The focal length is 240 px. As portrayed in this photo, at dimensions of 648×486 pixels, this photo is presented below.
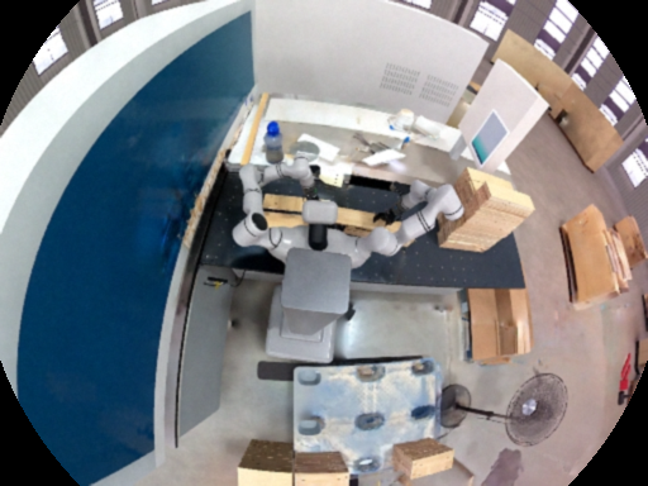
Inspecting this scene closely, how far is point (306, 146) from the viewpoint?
137.2 cm

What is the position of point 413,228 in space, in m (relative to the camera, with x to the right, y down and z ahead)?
(0.280, -0.046, 0.709)

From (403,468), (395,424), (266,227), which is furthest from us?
(395,424)

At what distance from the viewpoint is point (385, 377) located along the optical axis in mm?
1646

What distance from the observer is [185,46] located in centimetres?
53.9

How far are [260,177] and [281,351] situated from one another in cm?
120.7

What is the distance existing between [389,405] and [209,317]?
153.0 centimetres

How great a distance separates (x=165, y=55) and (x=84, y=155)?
1.413 feet

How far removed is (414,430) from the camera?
4.749ft

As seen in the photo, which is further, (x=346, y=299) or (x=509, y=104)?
(x=509, y=104)

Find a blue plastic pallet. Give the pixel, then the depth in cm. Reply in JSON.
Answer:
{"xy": [360, 418], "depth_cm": 148.4}

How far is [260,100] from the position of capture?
1.567 metres

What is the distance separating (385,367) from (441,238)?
1.117 metres

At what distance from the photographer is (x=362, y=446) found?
137.5cm

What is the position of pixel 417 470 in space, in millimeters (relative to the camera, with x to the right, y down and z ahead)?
(637, 1556, 999)

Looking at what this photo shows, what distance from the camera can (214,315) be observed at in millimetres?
1514

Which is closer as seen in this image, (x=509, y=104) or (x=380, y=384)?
(x=509, y=104)

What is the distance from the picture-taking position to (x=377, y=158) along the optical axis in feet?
4.527
